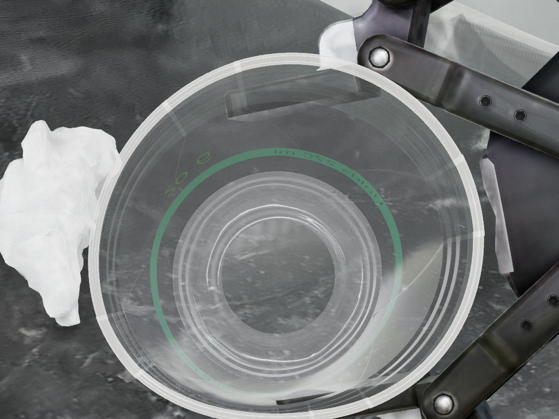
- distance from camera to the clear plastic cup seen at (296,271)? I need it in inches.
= 17.3
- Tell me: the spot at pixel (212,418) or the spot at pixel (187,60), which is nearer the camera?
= spot at pixel (212,418)
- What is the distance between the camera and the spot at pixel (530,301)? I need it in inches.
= 14.3
